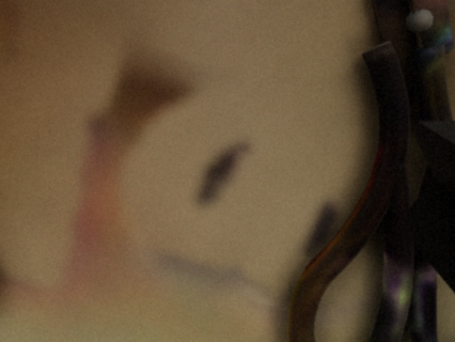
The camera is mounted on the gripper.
[request] Need the left-right offset of the spot at pixel (59, 312) wrt the fingertips. In inches, please. Roughly is fine.
[reply] 2 inches to the left
[request] What offset, measured in the gripper's frame, separates the fingertips from the spot at pixel (47, 156)? In inches, please. Roughly is fine.
[reply] 2 inches to the left, 1 inch down, 3 inches forward
[request] if the hand moves 5.1 inches straight ahead, does it still fall short of the spot at pixel (59, 312)
True or false?
[reply] False
[request] Is the gripper going to be short of the spot at pixel (199, 211) even after moving 4 inches in the direction it points? True or false?
[reply] False
[request] Report the horizontal and vertical correction that brings the gripper in line with the spot at pixel (199, 211). In inches, please. Roughly is fine.
[reply] 0 inches to the right, 2 inches down
